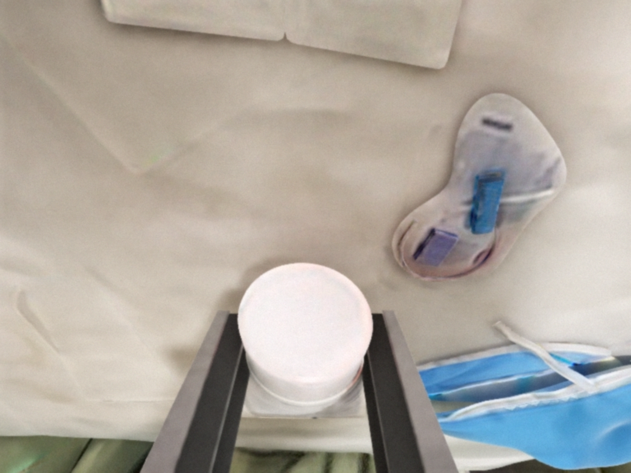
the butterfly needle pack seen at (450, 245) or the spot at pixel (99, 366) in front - The butterfly needle pack seen at (450, 245)
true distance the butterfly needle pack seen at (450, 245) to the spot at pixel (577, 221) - 66 mm
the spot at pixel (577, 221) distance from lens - 147 mm
